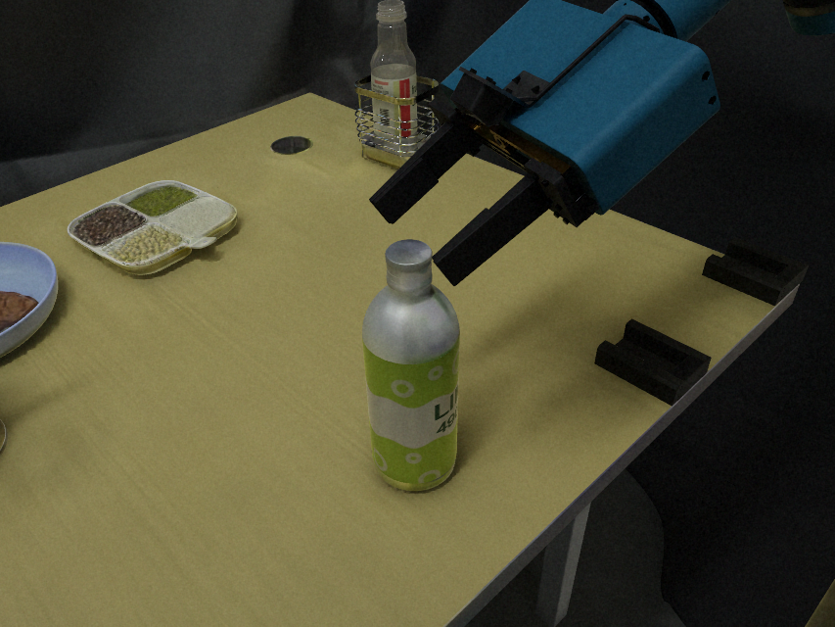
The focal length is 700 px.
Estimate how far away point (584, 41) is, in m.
0.40
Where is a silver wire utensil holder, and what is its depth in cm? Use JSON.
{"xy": [394, 160], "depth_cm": 93.5}
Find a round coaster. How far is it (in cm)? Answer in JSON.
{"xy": [0, 440], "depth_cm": 58.9}
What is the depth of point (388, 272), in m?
0.44
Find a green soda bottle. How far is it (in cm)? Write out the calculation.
Position in the image: (399, 349)
Edges: (366, 387), (457, 387)
Size in pixels = 457 − 366 = 91 px
Actual size ≈ 6.3 cm
Depth = focal length × actual size / size in pixels = 700 × 6.3 / 91 = 48.5 cm
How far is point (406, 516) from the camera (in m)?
0.51
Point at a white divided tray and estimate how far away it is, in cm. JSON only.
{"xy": [163, 239], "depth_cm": 80.4}
